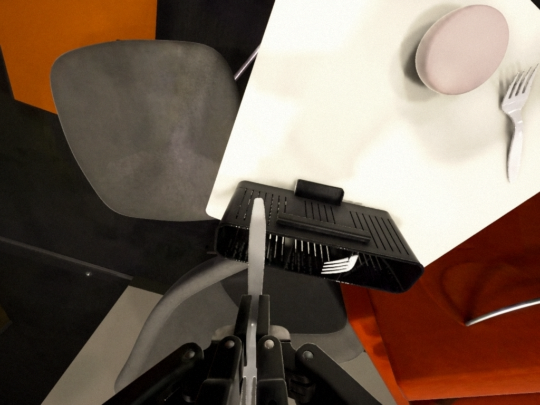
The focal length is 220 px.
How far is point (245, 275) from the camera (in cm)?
81.1
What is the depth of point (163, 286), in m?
1.609
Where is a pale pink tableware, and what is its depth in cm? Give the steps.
Location: (442, 63)
Opposite edges: (436, 21), (490, 76)
Span in the image = √((490 - 436)² + (76 - 21)²) = 77 px
Actual span ≈ 7.8 cm
Depth = focal length × actual span / span in the image = 220 × 7.8 / 77 = 22.3 cm
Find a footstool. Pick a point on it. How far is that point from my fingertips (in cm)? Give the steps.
Where the fingertips would meet: pixel (255, 306), depth ≈ 15.5 cm
Footstool: pixel (175, 147), depth ≈ 60.2 cm
Forward = object depth - fingertip depth = 60.2 - 15.5 = 44.7 cm
Right of the fingertips ≈ -24.9 cm
Down from the fingertips ≈ -22.5 cm
Distance = √(forward² + right² + down²) = √(44.7² + (-24.9)² + (-22.5)²) = 55.9 cm
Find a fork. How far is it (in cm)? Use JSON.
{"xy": [511, 108], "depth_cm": 26.7}
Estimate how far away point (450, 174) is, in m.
0.319
